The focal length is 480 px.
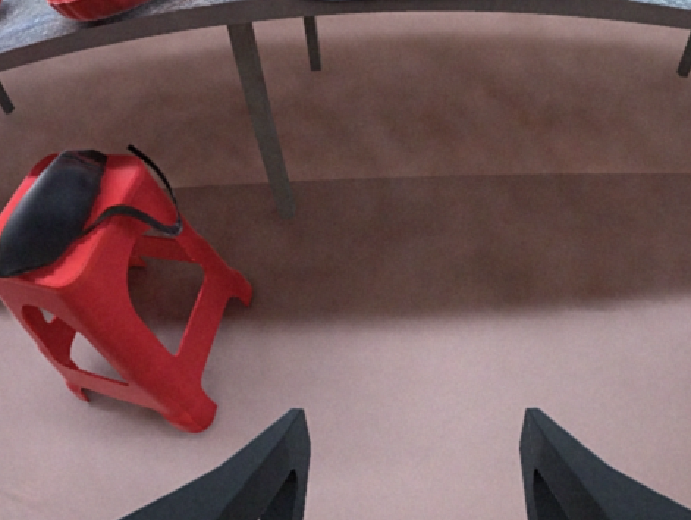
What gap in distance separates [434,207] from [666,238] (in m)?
0.65

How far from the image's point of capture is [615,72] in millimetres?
1540

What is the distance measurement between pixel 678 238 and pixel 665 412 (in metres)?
0.51

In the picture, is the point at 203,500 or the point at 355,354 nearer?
the point at 203,500

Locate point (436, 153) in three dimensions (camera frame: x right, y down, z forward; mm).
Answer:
(262, -309, 1351)

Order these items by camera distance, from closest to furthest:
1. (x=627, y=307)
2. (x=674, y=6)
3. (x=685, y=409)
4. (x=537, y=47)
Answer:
(x=674, y=6) < (x=685, y=409) < (x=627, y=307) < (x=537, y=47)

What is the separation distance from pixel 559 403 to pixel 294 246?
2.388 ft

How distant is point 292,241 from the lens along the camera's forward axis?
1217 mm

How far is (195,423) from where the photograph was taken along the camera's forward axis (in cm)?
92.0

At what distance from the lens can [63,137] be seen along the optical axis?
1.65 m

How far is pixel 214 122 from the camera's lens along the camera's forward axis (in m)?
1.56

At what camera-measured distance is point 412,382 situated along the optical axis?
96.4 cm

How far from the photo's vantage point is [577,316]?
0.99 metres

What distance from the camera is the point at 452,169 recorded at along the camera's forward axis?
4.285 ft

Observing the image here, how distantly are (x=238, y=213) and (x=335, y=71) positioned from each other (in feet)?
2.36

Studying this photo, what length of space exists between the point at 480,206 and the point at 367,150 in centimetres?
38.4

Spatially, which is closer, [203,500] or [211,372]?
[203,500]

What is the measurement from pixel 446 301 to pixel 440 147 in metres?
0.52

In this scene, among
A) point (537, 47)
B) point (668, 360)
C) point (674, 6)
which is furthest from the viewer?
point (537, 47)

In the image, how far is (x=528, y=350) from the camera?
3.174 feet

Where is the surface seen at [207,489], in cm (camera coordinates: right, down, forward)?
(-2.3, 3.7, 6.9)

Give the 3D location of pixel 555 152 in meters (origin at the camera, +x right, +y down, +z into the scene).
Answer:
(0.623, -0.321, 1.309)

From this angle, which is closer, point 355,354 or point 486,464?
point 486,464
